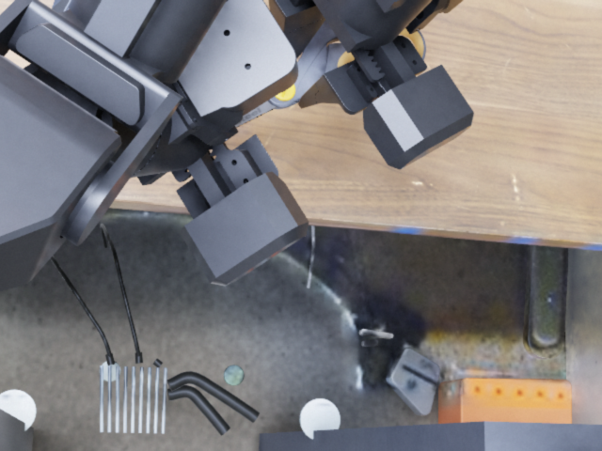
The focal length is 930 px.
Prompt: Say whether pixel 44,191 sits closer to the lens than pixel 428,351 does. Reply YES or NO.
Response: YES

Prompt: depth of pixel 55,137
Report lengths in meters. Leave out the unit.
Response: 0.334

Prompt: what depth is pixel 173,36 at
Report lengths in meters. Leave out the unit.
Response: 0.387

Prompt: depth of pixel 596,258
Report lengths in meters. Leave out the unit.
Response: 1.624

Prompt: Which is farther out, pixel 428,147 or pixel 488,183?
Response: pixel 488,183

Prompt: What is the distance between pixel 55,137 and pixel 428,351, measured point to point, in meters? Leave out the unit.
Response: 1.367

